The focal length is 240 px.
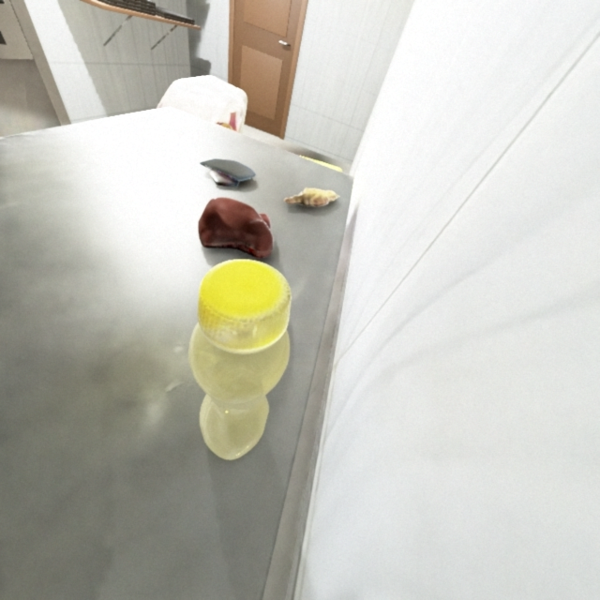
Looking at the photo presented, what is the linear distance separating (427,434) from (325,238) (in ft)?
1.267

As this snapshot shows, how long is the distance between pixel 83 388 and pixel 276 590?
9.08 inches

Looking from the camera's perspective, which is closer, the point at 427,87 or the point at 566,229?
the point at 566,229

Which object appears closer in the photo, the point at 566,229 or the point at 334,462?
the point at 566,229

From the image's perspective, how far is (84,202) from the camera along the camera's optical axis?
1.116 ft

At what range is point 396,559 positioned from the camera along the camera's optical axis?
0.086m

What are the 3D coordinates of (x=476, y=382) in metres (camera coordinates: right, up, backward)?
(0.060, -0.028, -0.080)

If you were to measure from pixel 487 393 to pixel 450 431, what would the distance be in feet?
0.066

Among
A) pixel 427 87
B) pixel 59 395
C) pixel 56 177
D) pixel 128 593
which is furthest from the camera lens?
pixel 56 177

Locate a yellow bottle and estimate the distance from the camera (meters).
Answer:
[227,383], 0.089 meters

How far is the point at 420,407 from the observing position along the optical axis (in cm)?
10.3

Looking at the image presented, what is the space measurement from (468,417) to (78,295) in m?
0.335

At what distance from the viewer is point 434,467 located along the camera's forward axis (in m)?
0.084

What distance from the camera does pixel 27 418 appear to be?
0.569 ft

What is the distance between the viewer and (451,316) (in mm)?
105

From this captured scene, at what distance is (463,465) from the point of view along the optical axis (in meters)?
0.074

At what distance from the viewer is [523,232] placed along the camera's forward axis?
8.4 cm

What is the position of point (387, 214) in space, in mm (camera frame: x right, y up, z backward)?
(107, 105, -287)
